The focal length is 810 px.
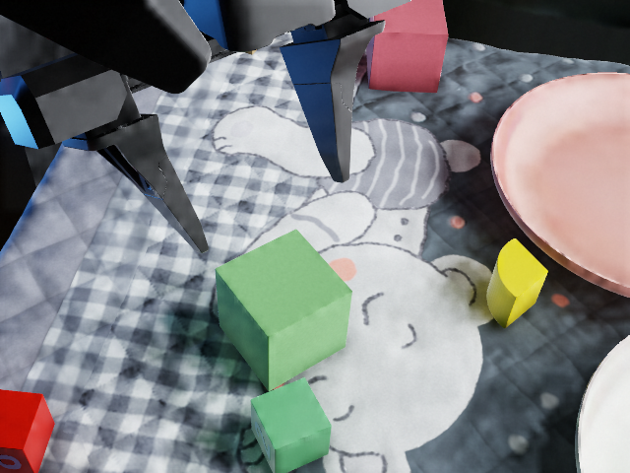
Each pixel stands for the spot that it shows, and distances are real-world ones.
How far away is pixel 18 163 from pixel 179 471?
0.457 m

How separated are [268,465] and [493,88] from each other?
0.334 m

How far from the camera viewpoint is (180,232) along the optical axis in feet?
1.215

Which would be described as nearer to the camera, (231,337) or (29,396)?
(29,396)

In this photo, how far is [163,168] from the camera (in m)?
0.345

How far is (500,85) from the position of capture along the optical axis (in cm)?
59.2

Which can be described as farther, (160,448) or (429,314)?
(429,314)

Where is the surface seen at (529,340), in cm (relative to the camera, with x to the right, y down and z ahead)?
(11.8, 5.7, 44.3)

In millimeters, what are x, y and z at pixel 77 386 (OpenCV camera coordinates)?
(-121, 77, 412)

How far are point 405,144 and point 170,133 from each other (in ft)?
0.517

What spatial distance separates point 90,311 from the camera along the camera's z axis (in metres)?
0.443

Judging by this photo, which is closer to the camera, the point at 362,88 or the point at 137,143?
the point at 137,143

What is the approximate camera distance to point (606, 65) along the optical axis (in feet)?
2.008

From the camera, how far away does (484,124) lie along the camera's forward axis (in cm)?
56.1

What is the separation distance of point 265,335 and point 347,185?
164 mm

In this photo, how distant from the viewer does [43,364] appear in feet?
1.380

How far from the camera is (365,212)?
50.1 centimetres
